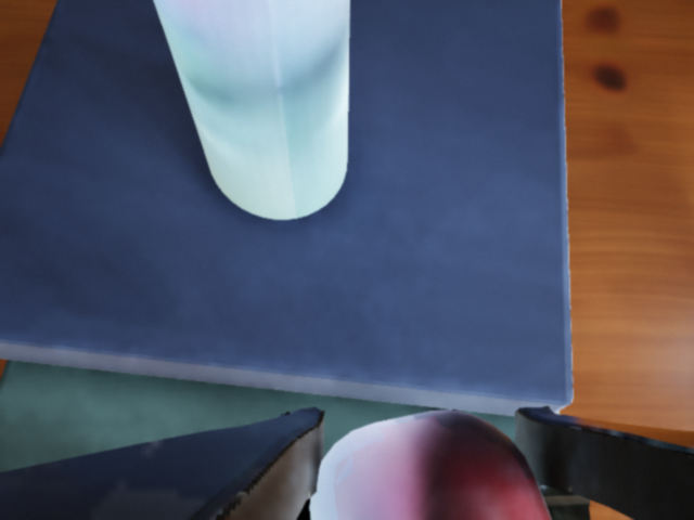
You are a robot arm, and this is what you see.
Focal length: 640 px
[request] How far does the spot at (497, 51) sit from the spot at (95, 225)?
A: 0.135 metres
B: 0.210 metres
[reply] A
[request] Find the distance between the spot at (95, 225) and the camera.
A: 0.180 metres
B: 0.071 metres
C: 0.113 metres
[reply] A
[request] Checking: how far is the spot at (28, 374) from my camera right now?
A: 0.189 metres
B: 0.104 metres
[reply] A
[request] Is the spot at (65, 454) less than 0.09 metres out from the lens?
A: No
B: Yes
[reply] A
[request] Tell me the distance between the spot at (65, 454) and the spot at (386, 225).
A: 0.073 metres
B: 0.032 metres
C: 0.048 metres
D: 0.111 metres
[reply] D
[request] Next, the distance between the spot at (28, 374) and the spot at (131, 7).
A: 0.122 metres
B: 0.039 metres
C: 0.217 metres
D: 0.069 metres
[reply] A
[request] Can you tell how far the spot at (386, 225) is from the camera?
A: 0.181 metres
B: 0.112 metres
[reply] A
[request] From this vantage point, how far off is the spot at (140, 213)?
A: 0.372 metres
B: 0.182 metres
[reply] B
